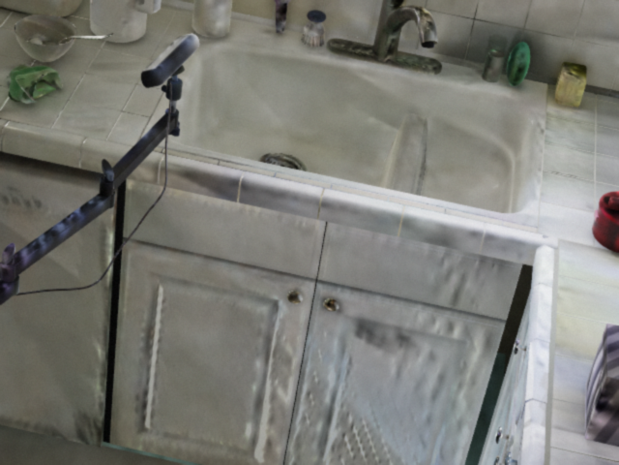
- the bowl near column 36, row 26 distance from viewpoint: 290 centimetres
- the bowl near column 36, row 26 to the cabinet door near column 221, row 345 straight line: 78 centimetres
- real distance the yellow sponge near column 567, row 81 to the green cloth near column 30, row 77: 114 centimetres
